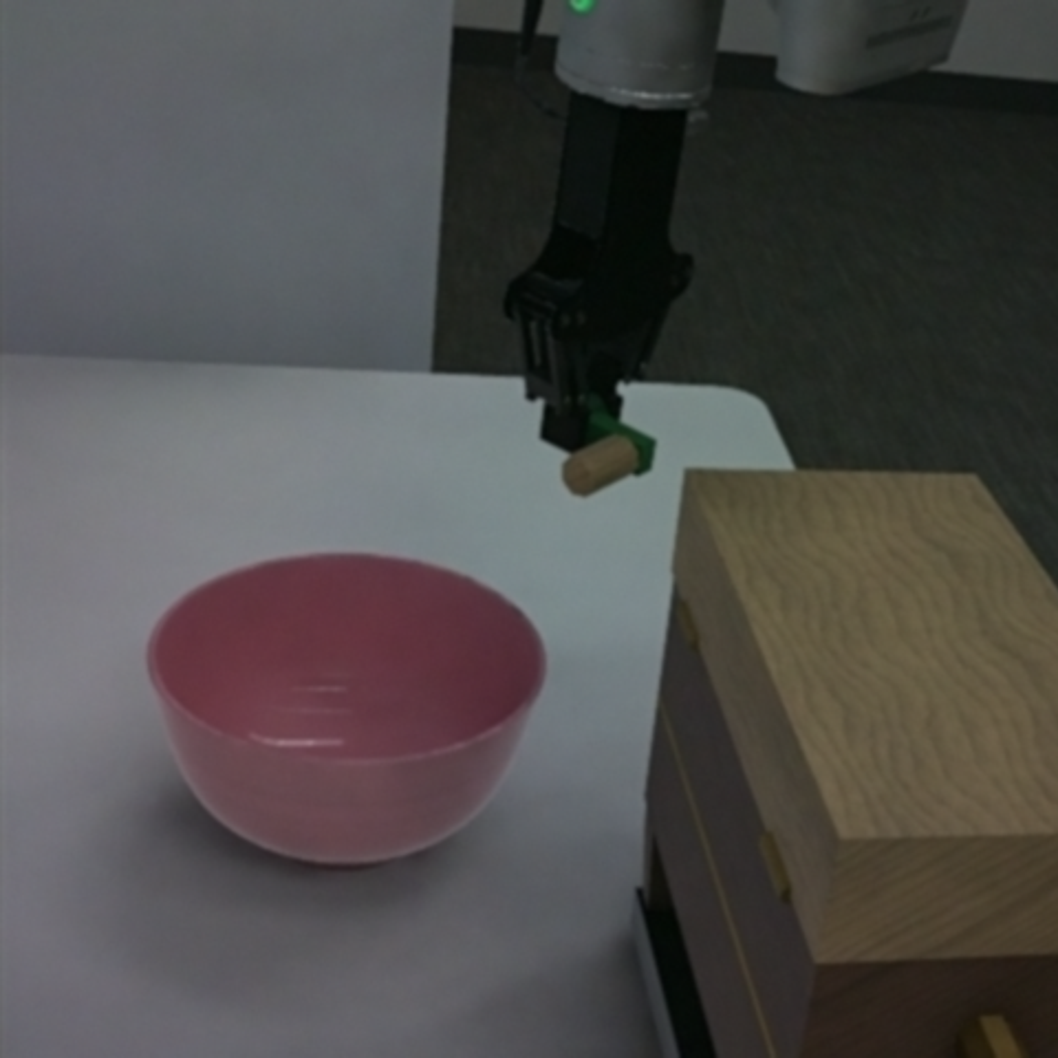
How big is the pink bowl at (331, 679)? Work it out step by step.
Real span ≈ 14.7 cm
Edges: (176, 761), (541, 639)
Span in the image = √((541 − 176)² + (761 − 639)²) = 385 px
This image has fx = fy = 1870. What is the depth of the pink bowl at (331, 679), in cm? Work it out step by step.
Depth = focal length × real span ÷ span in the image = 1870 × 14.7 ÷ 385 = 71.4 cm
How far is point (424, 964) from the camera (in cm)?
68.2
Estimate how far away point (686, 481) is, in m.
0.62
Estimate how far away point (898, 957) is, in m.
0.48
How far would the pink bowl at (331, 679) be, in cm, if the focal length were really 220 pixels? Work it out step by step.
Depth = focal length × real span ÷ span in the image = 220 × 14.7 ÷ 385 = 8.4 cm
